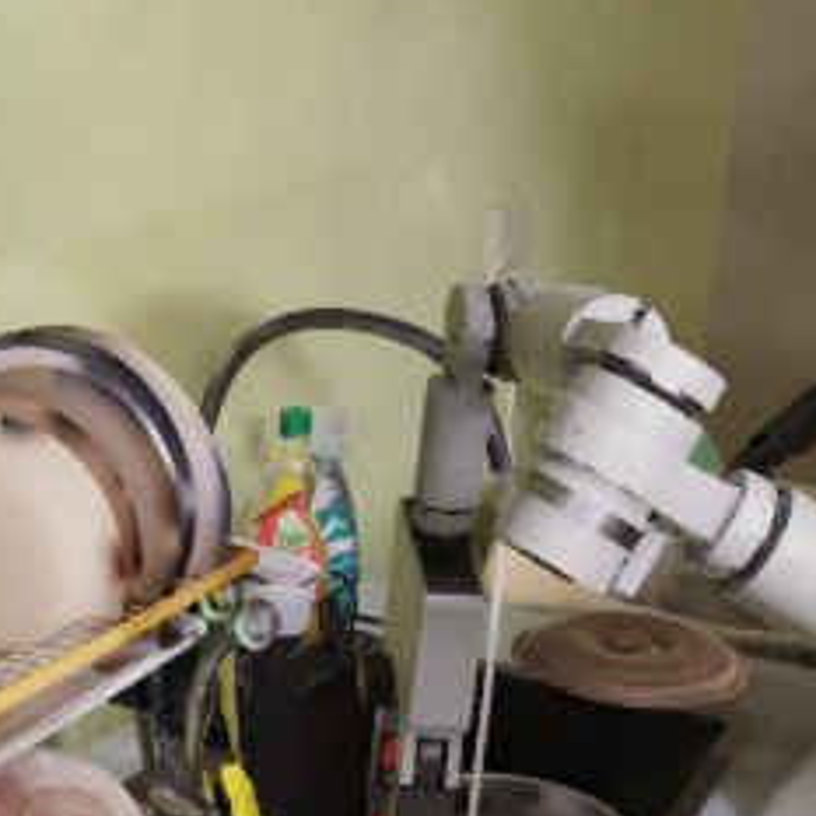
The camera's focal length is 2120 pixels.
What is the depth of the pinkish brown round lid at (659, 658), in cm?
237.8
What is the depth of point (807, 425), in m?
2.25
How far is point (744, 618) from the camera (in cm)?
287.5
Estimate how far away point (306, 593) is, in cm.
200.2
